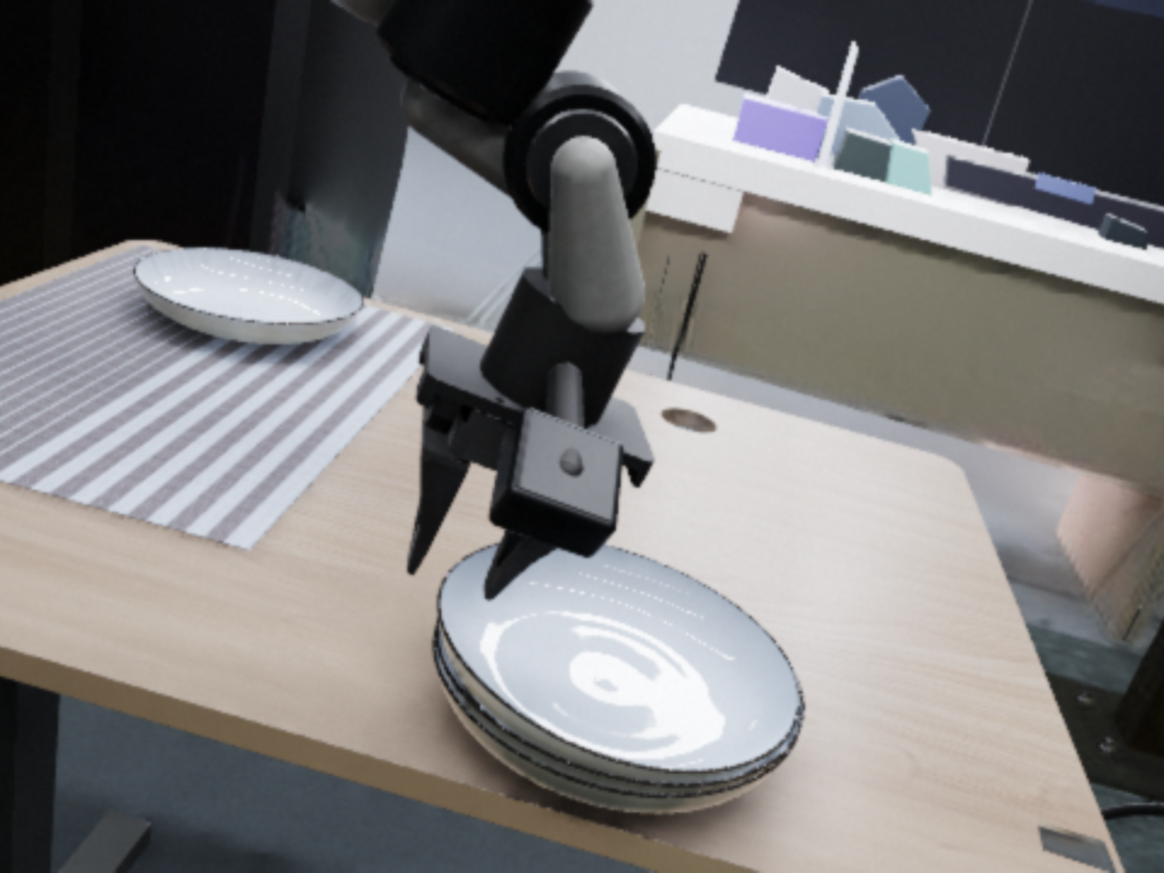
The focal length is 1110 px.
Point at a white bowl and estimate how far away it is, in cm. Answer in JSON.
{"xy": [299, 299], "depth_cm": 97.6}
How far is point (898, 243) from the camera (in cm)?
209.6
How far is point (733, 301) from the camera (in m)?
2.191
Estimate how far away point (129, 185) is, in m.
2.038
